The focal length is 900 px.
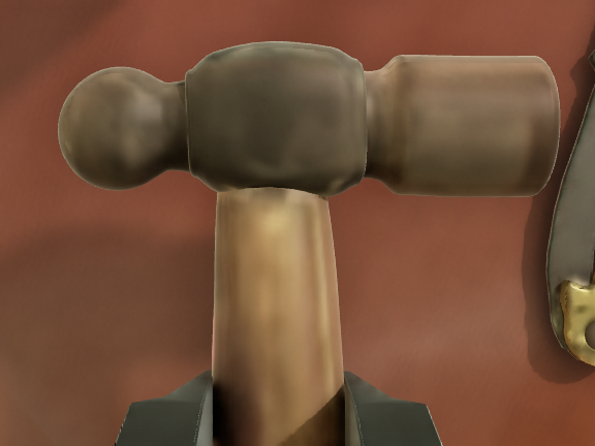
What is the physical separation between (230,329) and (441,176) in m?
0.05

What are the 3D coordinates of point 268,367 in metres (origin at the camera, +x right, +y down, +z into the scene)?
(-0.005, 0.026, 0.165)

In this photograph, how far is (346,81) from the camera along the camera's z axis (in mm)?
164

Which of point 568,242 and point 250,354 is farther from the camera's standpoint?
point 568,242

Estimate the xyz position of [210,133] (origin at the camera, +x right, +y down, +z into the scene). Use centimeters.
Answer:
(-1.6, -1.6, 16.4)

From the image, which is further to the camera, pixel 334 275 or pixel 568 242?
pixel 568 242

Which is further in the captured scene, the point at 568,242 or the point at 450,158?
the point at 568,242

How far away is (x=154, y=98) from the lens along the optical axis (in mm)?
168

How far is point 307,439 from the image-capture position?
166 millimetres

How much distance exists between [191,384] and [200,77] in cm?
5.7

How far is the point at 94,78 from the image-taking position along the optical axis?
0.17m

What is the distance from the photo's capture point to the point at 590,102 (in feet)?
0.76

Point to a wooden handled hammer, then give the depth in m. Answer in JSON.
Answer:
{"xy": [410, 129], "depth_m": 0.165}

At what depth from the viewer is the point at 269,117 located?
16.2cm

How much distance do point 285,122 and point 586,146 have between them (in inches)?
4.04

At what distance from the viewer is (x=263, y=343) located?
16.5 centimetres

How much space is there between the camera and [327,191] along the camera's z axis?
0.17 metres

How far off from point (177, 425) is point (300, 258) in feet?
0.13
